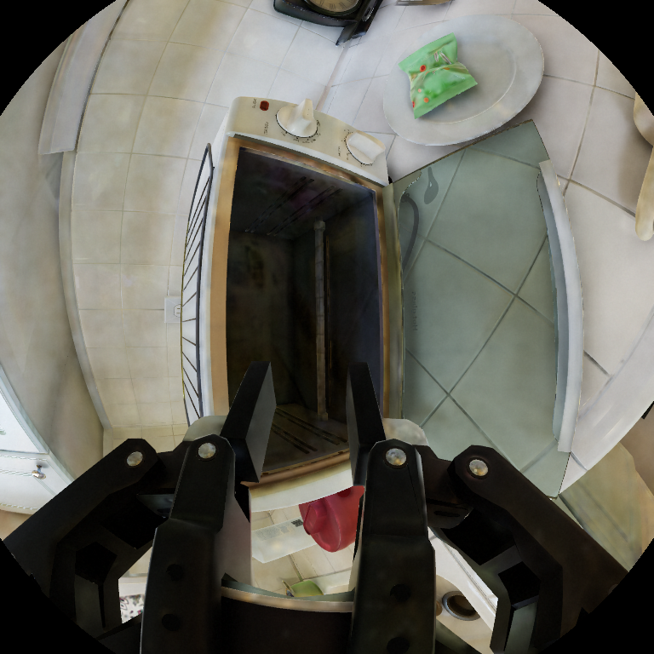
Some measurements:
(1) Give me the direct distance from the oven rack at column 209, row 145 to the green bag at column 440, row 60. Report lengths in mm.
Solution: 260
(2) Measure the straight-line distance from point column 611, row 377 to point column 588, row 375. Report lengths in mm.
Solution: 21
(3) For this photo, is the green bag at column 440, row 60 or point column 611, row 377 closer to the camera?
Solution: point column 611, row 377
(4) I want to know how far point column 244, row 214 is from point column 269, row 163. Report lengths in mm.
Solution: 118
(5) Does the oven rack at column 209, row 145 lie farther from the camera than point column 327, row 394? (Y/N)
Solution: N
